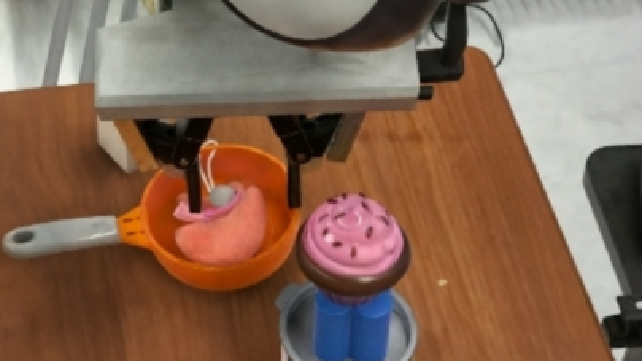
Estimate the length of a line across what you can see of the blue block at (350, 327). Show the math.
Real size: about 3.4 cm
Opposite edges: (315, 327), (388, 327)
Apparent size = 388 - 315 = 73 px
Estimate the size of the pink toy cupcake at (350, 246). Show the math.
Real size: about 4.8 cm
Opposite edges: (314, 210), (391, 287)
Apparent size = sqrt((391 - 314)^2 + (287 - 210)^2) = 109 px
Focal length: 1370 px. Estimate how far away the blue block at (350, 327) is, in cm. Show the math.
Depth = focal length * real size / apparent size = 1370 * 3.4 / 73 = 63.8 cm
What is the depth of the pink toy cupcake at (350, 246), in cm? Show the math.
Depth = focal length * real size / apparent size = 1370 * 4.8 / 109 = 60.3 cm
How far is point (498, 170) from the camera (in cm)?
81.0
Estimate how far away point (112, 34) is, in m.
0.578
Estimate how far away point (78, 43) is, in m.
2.049
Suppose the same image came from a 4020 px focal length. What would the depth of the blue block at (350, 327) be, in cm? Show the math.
Depth = focal length * real size / apparent size = 4020 * 3.4 / 73 = 187.2 cm
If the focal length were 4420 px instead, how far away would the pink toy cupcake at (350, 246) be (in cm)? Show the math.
Depth = focal length * real size / apparent size = 4420 * 4.8 / 109 = 194.6 cm
